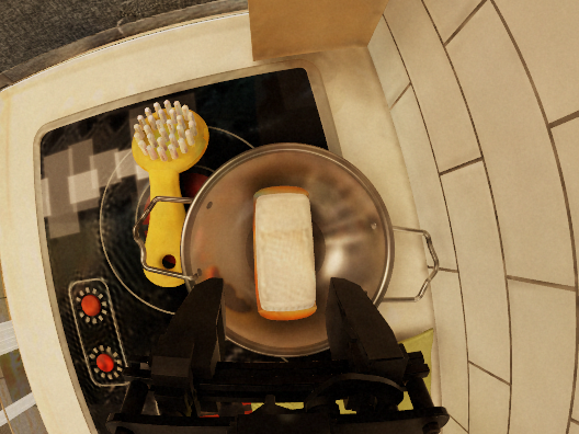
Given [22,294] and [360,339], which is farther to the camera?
[22,294]

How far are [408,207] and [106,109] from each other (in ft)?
0.63

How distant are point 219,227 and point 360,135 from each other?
0.10m

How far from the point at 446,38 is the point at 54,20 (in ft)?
1.30

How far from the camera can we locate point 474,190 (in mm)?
126

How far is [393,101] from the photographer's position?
7.16 inches

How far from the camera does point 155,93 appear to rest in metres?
0.18

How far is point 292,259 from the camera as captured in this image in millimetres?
146

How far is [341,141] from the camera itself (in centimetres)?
18.6

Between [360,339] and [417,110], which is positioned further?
[417,110]

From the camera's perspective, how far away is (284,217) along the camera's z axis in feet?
0.49

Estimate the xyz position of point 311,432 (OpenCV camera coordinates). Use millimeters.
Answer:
(6, 53, 69)

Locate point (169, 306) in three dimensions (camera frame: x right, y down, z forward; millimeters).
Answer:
(-65, 50, 169)

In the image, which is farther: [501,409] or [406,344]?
[406,344]

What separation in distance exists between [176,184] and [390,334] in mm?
121

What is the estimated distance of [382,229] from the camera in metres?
0.15

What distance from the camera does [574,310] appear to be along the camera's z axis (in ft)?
0.25
